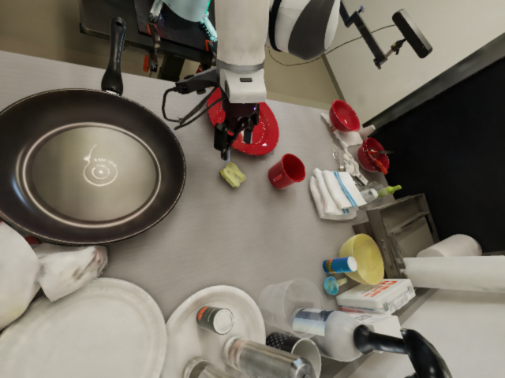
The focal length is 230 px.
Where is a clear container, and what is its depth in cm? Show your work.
Pixel: (298, 309)
Edge pixels: (262, 290), (323, 316)
Apparent size = √((323 − 262)² + (316 − 290)²) = 66 px
Real size ≈ 14.5 cm
Distance from the camera = focal length × real size ÷ apparent size = 230 × 14.5 ÷ 66 = 50.5 cm
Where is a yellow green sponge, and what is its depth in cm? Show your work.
Pixel: (233, 179)
Edge pixels: (224, 167), (240, 183)
Apparent size = √((240 − 224)² + (183 − 167)²) = 23 px
Real size ≈ 6.0 cm
Distance from the camera = focal length × real size ÷ apparent size = 230 × 6.0 ÷ 23 = 60.0 cm
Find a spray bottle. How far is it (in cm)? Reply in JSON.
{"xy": [341, 342], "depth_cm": 44.7}
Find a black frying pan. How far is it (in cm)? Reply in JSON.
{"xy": [114, 164], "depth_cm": 48.0}
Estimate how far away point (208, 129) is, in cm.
65.2
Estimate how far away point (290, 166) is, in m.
0.722
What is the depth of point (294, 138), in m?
0.850
